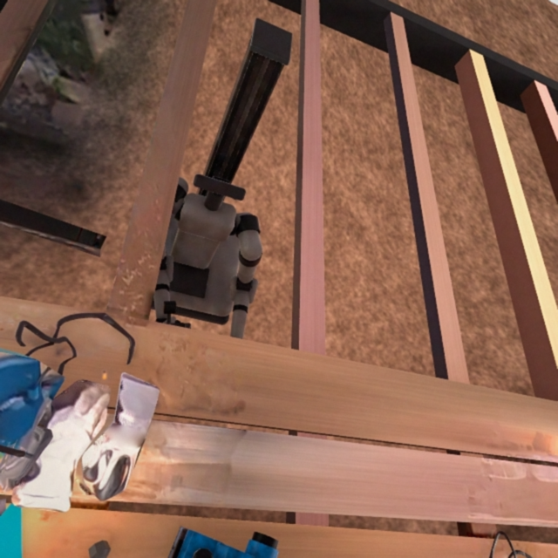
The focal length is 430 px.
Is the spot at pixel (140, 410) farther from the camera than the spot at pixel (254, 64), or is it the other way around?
The spot at pixel (254, 64)
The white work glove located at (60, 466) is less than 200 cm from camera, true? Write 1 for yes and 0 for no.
1
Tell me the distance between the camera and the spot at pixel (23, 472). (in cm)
71.5 cm
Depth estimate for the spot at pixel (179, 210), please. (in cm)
155.9 cm
